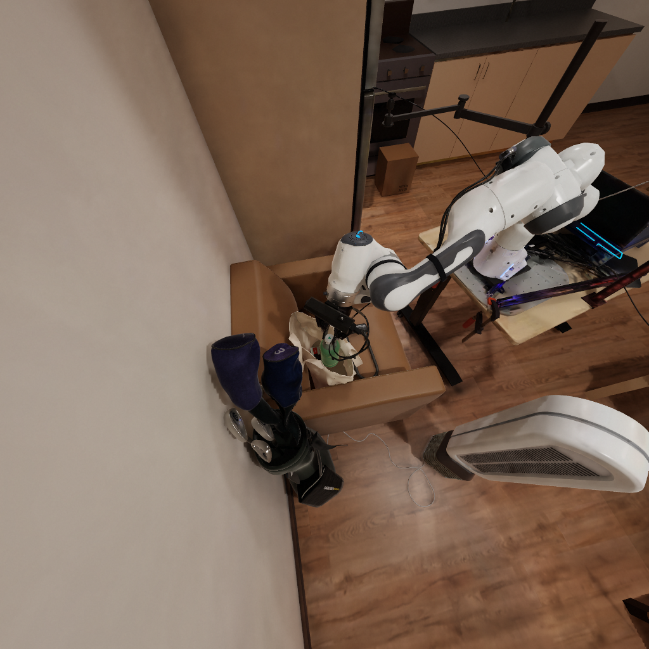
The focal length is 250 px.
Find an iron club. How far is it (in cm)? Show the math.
Pixel: (235, 418)
Opposite edges: (227, 410), (244, 442)
Apparent size = √((244 - 227)² + (442 - 410)²) = 36 px
Actual size ≈ 9.8 cm
Distance = focal length × actual size / apparent size = 250 × 9.8 / 36 = 68.1 cm
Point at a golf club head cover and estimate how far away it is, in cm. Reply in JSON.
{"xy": [289, 371], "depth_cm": 60.7}
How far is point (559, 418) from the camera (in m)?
0.567
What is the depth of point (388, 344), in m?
1.241
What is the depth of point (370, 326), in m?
1.294
